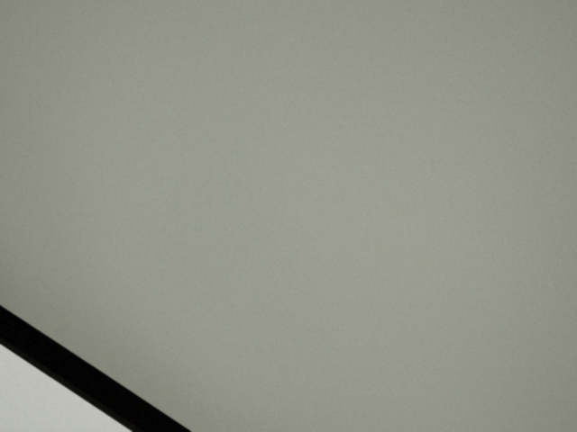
is the spot at (441, 135) closer than 35 centimetres to the camera
Yes or no?
=> No
I'd like the distance from the camera to the spot at (261, 411). A rough figure will do.
=> 79 centimetres
Using depth, how far is the spot at (335, 40) from the spot at (285, 141)? A rough figure will do.
=> 7 centimetres
What's the depth to the spot at (335, 40)? A rough figure will do.
=> 64 centimetres
How far is the spot at (444, 403) from where the picture was taken? A rough figure will do.
=> 68 centimetres
Distance of the spot at (123, 161) from the lens? A rough figure will do.
=> 79 centimetres
What is the distance between the camera and the spot at (335, 67)? A rough figure will do.
=> 65 centimetres
Camera-to-spot at (285, 141) range? A rough figure will do.
=> 69 centimetres
